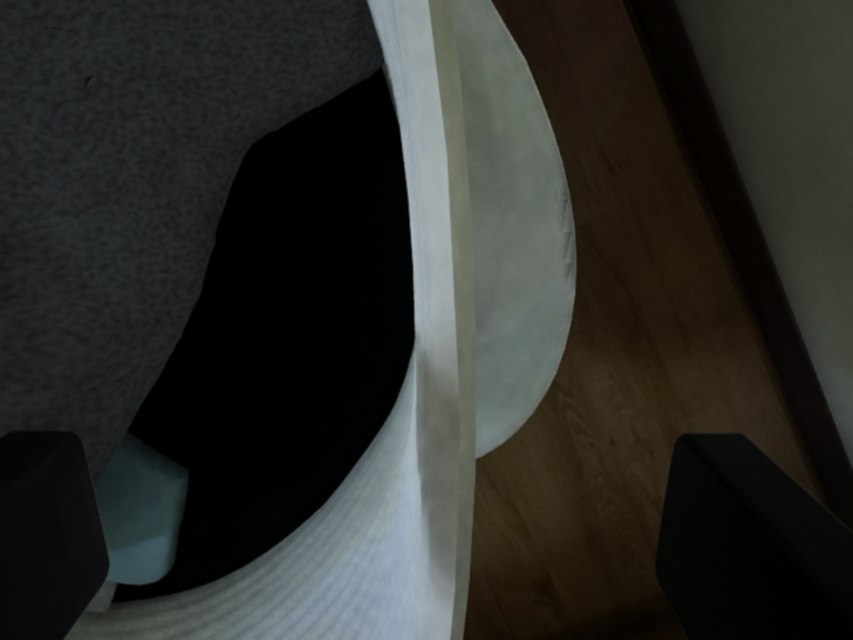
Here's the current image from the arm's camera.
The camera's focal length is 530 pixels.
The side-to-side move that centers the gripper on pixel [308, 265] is 4.3 centimeters to the left.
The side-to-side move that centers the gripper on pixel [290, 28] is 3.2 centimeters to the left.
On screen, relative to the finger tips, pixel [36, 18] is higher.
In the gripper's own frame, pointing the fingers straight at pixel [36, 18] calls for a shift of 8.6 centimeters to the left and 7.0 centimeters up.
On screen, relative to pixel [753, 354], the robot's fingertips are lower.
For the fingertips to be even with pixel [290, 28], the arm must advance 9.9 centimeters.
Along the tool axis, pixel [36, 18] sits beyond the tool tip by 7.8 centimeters.
